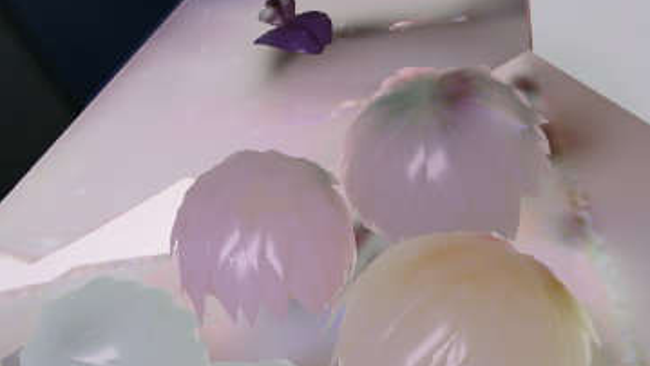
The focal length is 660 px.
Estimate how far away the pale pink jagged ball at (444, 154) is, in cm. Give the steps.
True size ≈ 6.8 cm
Endpoints: (340, 159), (550, 149)
Apparent size = √((550 - 340)² + (159 - 149)²) = 210 px
Depth = focal length · true size / apparent size = 660 · 6.8 / 210 = 21.4 cm
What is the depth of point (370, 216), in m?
0.231
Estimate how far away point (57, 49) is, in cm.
228.1
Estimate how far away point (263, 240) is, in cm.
20.4
